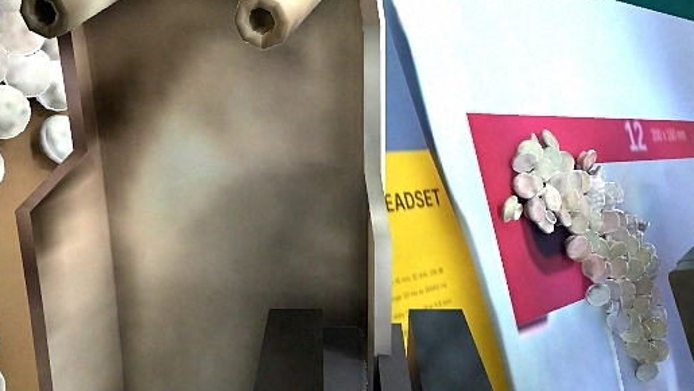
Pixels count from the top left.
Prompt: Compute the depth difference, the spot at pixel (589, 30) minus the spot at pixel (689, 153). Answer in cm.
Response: -8.7

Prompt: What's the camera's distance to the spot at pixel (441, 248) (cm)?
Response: 35.3

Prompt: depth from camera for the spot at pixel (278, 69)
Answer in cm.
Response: 7.2

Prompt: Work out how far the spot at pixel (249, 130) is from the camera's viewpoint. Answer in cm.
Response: 7.5

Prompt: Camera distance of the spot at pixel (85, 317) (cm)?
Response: 8.0

